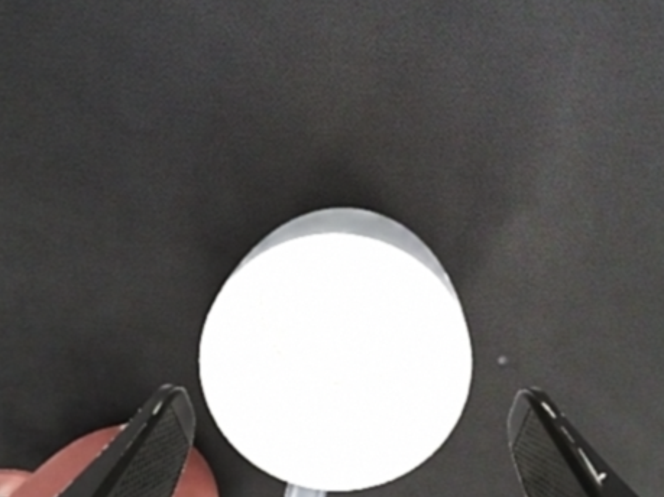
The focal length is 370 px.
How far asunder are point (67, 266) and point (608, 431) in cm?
30.3

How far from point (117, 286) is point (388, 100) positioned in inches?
6.54

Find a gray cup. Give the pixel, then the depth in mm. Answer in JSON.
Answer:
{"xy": [384, 379], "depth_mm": 177}

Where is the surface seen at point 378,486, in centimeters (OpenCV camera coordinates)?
(2.8, 13.7, 20.1)

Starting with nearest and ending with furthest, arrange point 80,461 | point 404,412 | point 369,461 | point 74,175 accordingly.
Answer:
point 369,461
point 404,412
point 80,461
point 74,175

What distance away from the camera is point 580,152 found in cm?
17.5

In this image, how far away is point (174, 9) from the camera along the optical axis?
18.5 centimetres

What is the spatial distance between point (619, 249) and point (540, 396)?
12.7 centimetres

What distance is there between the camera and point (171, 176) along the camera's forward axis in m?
0.19

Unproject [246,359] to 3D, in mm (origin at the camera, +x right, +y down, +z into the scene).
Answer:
(-34, 47, 154)

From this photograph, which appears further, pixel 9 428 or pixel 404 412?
pixel 9 428

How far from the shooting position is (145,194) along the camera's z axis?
195 mm

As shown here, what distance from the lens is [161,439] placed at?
10.0 centimetres

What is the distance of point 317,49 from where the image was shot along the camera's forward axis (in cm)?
18.1

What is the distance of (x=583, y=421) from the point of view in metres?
0.19

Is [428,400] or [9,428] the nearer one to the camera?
[428,400]

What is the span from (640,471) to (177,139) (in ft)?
1.00

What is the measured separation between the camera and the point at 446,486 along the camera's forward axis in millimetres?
198
